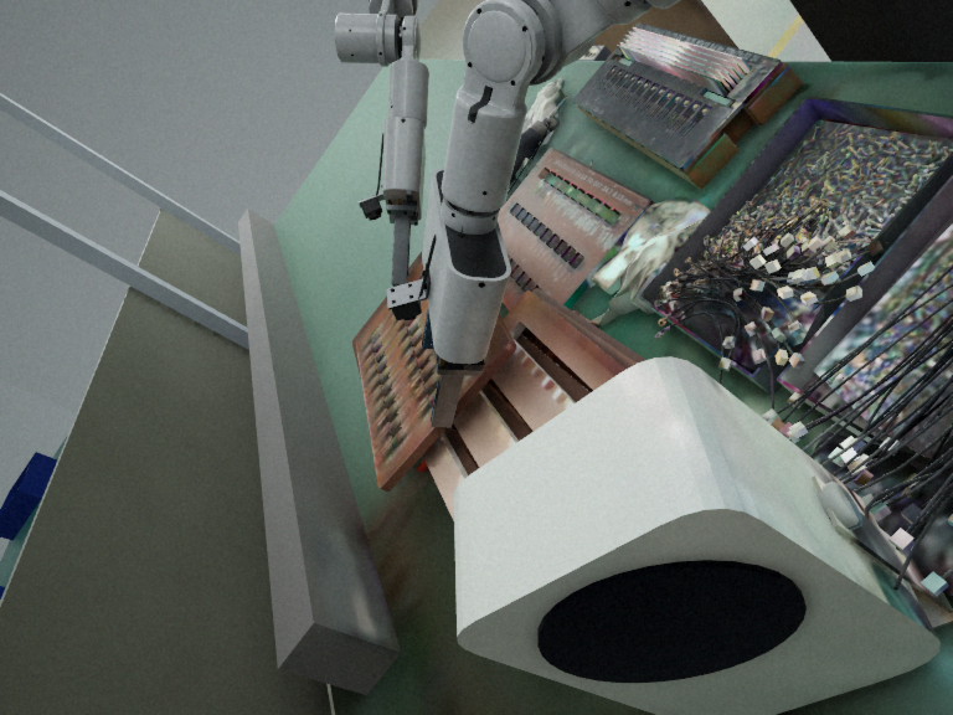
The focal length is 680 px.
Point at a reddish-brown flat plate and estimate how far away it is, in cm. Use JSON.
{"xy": [546, 263], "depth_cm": 82.9}
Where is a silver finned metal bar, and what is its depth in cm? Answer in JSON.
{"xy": [673, 58], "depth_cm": 77.6}
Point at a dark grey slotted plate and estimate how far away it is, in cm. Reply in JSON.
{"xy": [613, 104], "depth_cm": 84.9}
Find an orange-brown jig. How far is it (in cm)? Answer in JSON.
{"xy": [722, 152], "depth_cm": 67.2}
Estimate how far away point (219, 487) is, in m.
1.030
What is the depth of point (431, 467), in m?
0.676
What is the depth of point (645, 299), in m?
0.625
